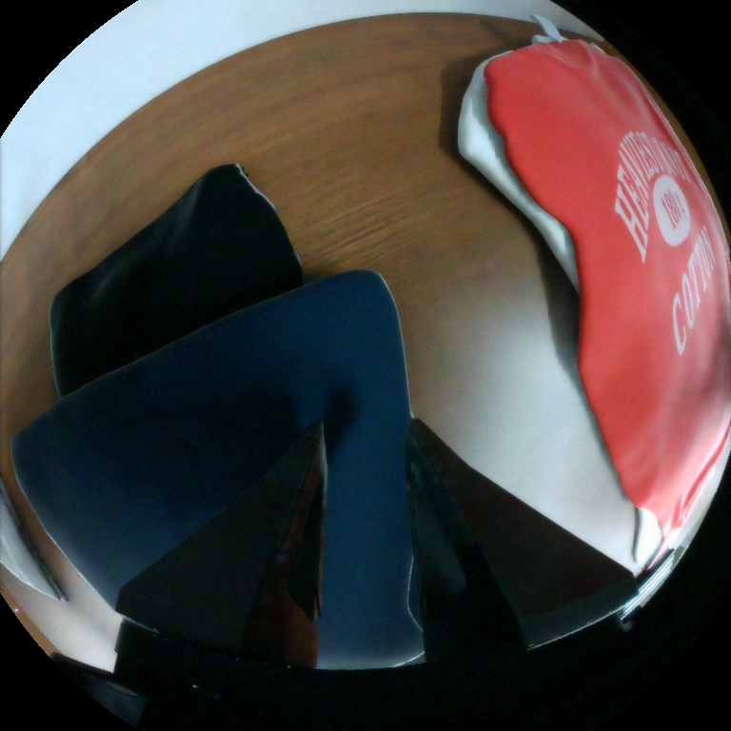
> If I'm looking through this camera, how far away is the red clothes at <592, 157>, in millimetres? Number only.
130
> Compute the norm of the vector from the red clothes at <592, 157> to the point at <398, 700>. I need it in millimetres. Number only.
269
> So how far away from us is the point at <398, 700> in this picture, in millimetres? Number only.
16
> What's the z-distance of the point at <480, 78> from the camera, in millimetres? Number only.
134
> Measure how far the point at <147, 337> and the point at <332, 579> are from each other. I need it in millimetres. Number only.
165
> From where the camera stands, is the point at <332, 579> or the point at <147, 337> closer?
point at <332, 579>
> I'm trying to tell which is farther from the camera, the point at <658, 483> or the point at <664, 241>.
point at <658, 483>
